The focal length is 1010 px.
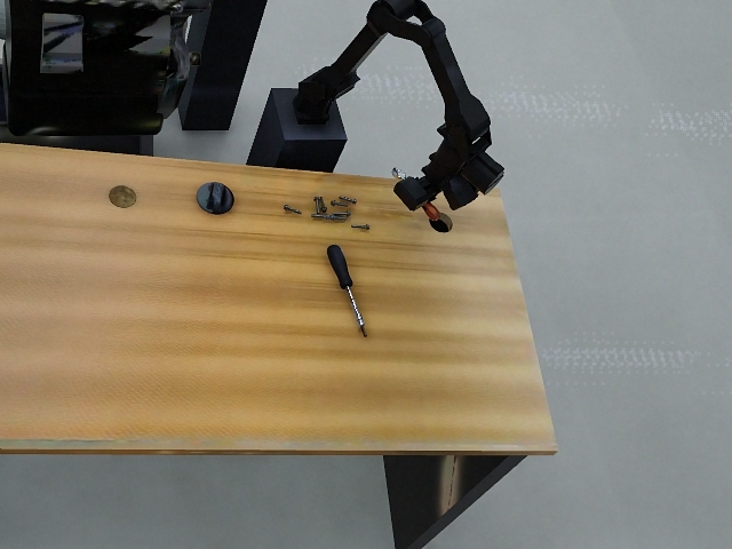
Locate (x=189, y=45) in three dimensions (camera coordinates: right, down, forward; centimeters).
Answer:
(-49.4, -64.1, 283.7)

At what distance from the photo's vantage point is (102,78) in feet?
7.207

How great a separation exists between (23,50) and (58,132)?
1.005 ft

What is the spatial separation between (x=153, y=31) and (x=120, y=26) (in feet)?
0.222

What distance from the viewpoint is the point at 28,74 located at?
2149mm

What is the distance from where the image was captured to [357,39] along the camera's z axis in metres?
1.916

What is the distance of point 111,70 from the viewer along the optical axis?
85.63 inches

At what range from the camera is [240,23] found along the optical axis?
2659 millimetres

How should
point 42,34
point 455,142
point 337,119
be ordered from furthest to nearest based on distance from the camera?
1. point 337,119
2. point 42,34
3. point 455,142

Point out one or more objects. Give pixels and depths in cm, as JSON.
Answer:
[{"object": "black round cap", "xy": [209, 195], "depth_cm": 194.7}, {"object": "black handled bit driver", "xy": [344, 280], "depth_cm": 193.0}, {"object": "brown disc", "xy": [122, 198], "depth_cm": 190.1}]

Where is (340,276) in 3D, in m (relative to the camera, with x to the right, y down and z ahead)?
(-0.049, 0.003, 1.936)

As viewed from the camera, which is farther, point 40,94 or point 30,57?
point 40,94

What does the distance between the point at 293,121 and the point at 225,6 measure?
62.1 centimetres

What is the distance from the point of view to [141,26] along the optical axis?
211.0 centimetres

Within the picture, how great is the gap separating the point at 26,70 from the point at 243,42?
73.0 cm

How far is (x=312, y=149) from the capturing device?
2.152m

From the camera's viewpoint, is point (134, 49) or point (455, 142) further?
point (134, 49)

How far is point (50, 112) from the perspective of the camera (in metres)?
2.288
